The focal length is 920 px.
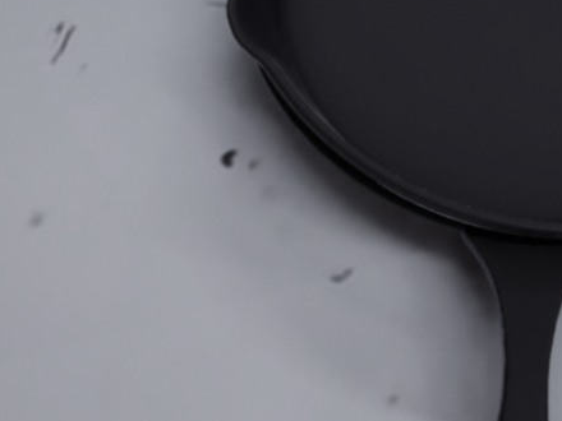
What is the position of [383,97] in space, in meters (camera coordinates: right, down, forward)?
(0.037, -0.041, 0.331)

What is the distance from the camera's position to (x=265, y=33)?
319mm

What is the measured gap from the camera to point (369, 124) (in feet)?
1.072

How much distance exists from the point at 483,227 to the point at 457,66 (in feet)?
0.252

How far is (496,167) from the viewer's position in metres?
0.318

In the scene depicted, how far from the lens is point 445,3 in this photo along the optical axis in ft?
1.145

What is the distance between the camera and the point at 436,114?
1.077 ft

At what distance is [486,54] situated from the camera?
13.34 inches

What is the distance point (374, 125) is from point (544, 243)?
0.248ft

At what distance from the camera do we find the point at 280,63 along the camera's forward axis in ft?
1.028

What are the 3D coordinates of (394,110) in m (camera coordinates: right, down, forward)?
(0.041, -0.036, 0.329)

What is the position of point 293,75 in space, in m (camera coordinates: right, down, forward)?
(0.004, -0.047, 0.322)

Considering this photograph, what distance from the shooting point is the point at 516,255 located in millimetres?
287

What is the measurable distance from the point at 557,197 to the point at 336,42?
0.328 ft

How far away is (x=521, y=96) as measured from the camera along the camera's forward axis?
0.331 m
